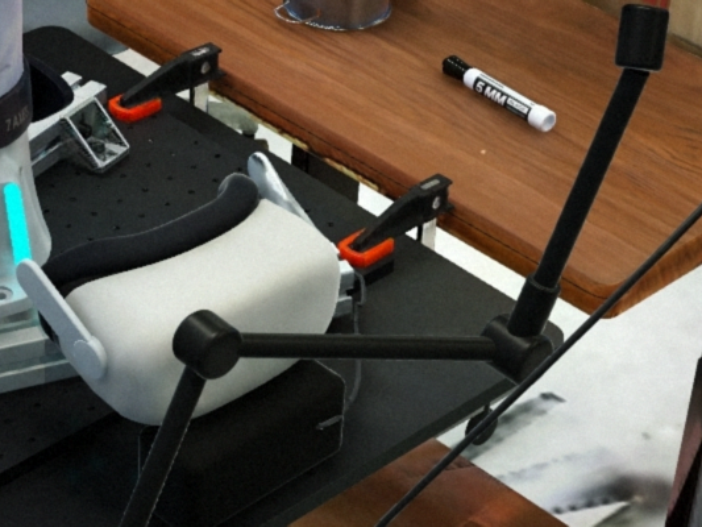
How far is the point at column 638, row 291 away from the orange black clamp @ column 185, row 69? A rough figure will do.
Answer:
~0.4 m
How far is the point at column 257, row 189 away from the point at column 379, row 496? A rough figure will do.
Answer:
~1.1 m
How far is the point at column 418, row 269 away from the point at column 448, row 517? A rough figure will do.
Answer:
~0.8 m
